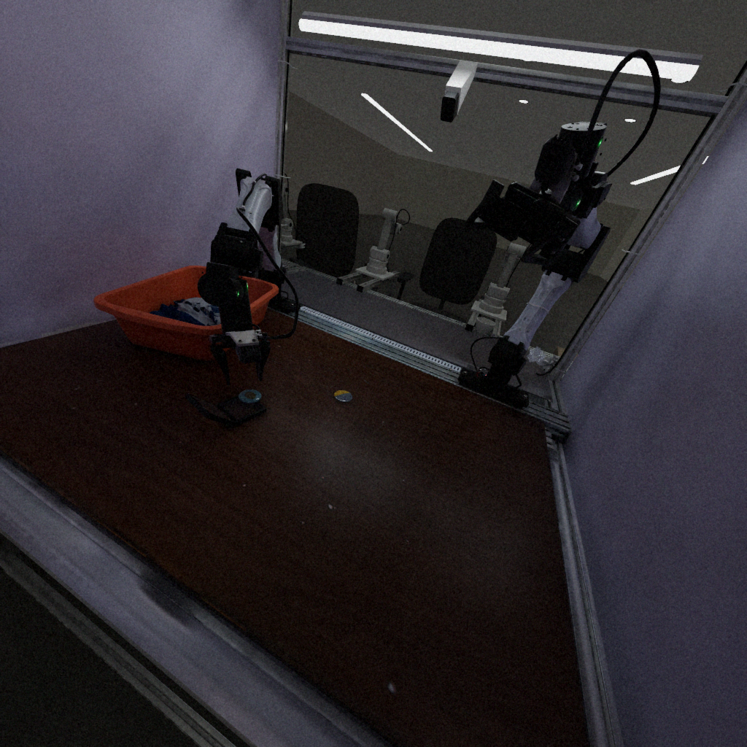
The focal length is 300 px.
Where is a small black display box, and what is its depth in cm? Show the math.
Pixel: (241, 414)
Endpoints: (196, 409), (264, 412)
Span in the image = √((264 − 196)² + (412 − 409)²) = 68 px
Physical span ≈ 12.8 cm
Depth = focal length × physical span ÷ span in the image = 300 × 12.8 ÷ 68 = 56.5 cm
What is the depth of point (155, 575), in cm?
35.7
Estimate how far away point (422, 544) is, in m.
0.45
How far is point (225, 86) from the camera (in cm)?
85.8
